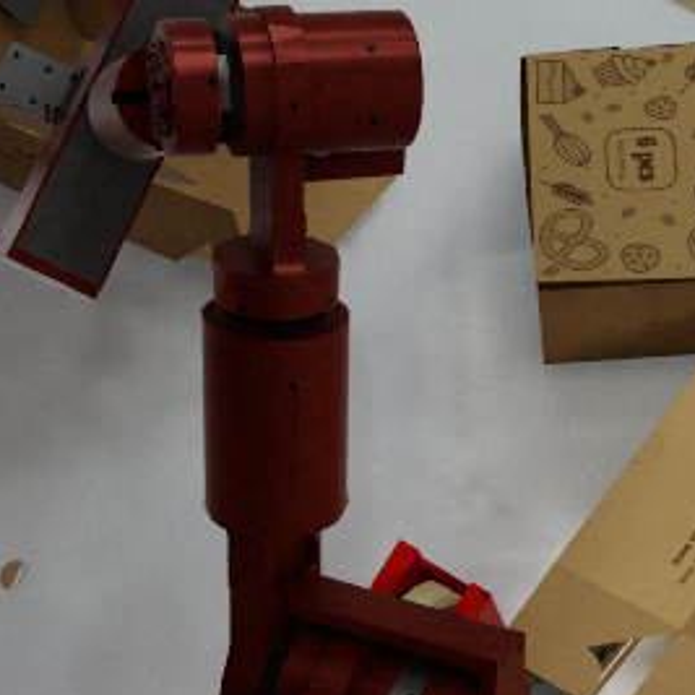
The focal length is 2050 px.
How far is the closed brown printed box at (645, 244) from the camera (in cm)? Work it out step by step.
True span: about 17.8 cm
Edge pixels: (628, 49), (656, 356)
Span in the image = sqrt((656 - 628)^2 + (356 - 49)^2) = 308 px
Depth = focal length * true span / span in the image = 2050 * 17.8 / 308 = 118.5 cm
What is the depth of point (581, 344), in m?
1.16
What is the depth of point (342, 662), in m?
0.86
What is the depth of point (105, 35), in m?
0.93
